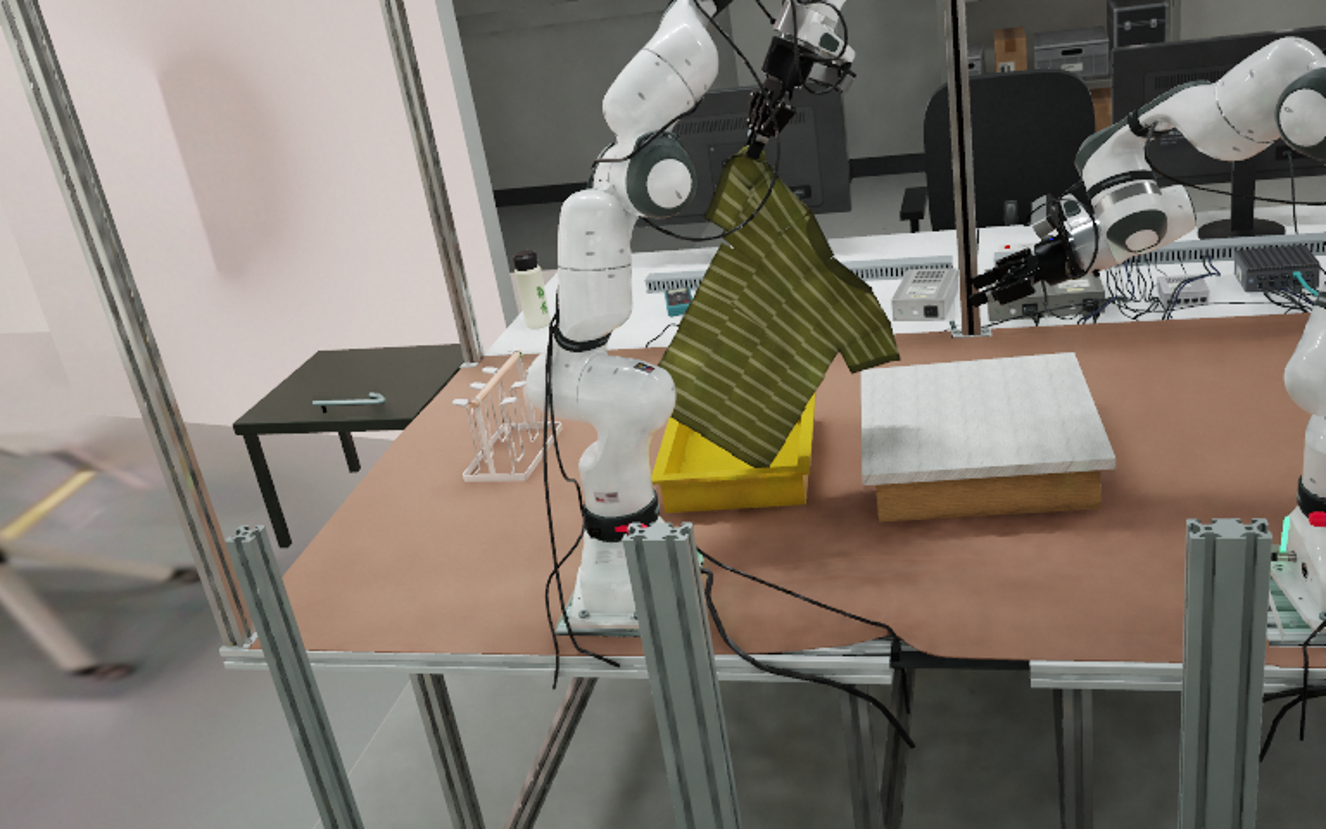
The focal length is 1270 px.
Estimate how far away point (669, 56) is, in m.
1.81
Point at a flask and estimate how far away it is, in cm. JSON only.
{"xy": [532, 299], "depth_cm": 322.7}
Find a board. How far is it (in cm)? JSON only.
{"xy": [943, 413], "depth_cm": 223.8}
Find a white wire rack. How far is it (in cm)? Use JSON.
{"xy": [508, 365], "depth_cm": 256.4}
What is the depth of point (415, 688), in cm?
209.0
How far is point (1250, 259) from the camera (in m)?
2.82
